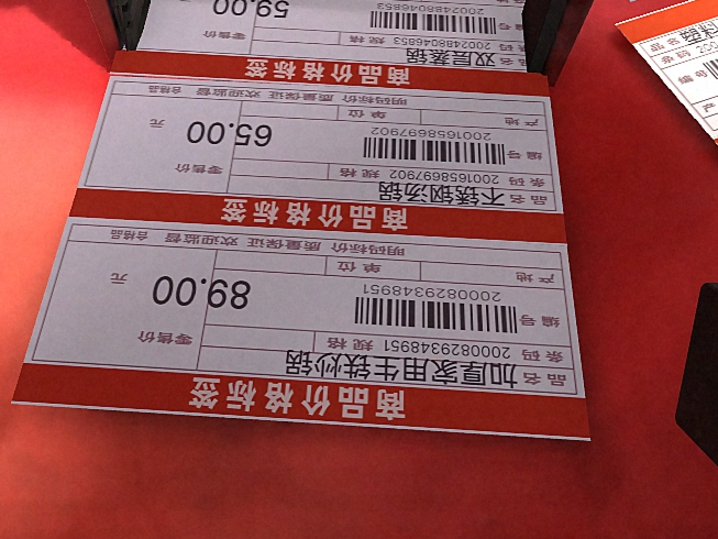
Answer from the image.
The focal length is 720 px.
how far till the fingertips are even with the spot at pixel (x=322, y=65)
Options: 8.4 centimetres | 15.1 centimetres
8.4 centimetres
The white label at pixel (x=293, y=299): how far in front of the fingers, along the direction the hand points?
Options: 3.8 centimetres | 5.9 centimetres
3.8 centimetres
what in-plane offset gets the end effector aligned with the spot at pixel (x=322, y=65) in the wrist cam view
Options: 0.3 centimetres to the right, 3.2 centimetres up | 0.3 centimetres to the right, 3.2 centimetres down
0.3 centimetres to the right, 3.2 centimetres up
